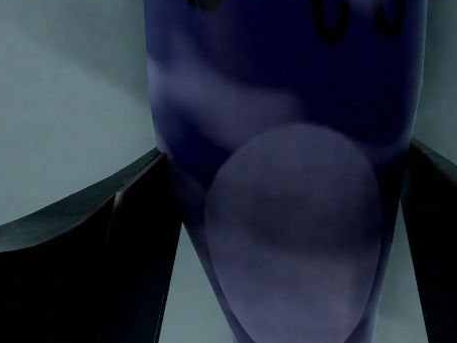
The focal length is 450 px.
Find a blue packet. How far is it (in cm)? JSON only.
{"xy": [318, 34], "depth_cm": 9.4}
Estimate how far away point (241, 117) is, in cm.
10.3
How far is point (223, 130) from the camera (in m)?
0.105
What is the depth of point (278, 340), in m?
0.141
